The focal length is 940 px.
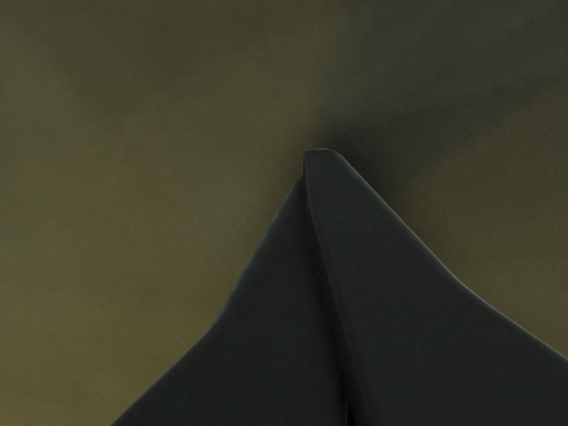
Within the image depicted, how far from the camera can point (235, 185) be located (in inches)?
3.64

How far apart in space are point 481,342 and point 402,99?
3.6 cm

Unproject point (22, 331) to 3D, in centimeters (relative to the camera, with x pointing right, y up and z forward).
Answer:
(-3.6, -1.6, 13.2)

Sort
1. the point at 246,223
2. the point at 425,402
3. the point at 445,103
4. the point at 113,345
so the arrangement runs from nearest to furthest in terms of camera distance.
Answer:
1. the point at 425,402
2. the point at 445,103
3. the point at 246,223
4. the point at 113,345

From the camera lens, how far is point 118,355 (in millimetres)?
126

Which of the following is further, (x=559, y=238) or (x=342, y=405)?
(x=559, y=238)

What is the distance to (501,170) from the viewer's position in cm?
7.8

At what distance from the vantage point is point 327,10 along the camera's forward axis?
0.241 ft

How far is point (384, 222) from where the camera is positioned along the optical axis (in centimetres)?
6.2

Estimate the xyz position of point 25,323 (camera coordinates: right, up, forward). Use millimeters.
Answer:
(-35, -15, 130)

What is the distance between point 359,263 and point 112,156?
0.159ft

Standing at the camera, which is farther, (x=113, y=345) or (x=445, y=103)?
(x=113, y=345)

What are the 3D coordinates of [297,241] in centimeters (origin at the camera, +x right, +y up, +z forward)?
(0.1, -0.2, 6.6)

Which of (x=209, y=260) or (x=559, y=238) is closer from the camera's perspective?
(x=559, y=238)

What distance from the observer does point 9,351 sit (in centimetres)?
13.8

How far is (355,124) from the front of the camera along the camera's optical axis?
0.081 m

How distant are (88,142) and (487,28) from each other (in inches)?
1.77

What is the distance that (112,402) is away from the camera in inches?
5.36

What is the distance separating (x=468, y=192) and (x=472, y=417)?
0.149 feet

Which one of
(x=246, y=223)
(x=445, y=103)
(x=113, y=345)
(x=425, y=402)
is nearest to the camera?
(x=425, y=402)

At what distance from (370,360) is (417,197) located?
0.043 metres

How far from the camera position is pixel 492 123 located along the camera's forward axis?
0.075 m
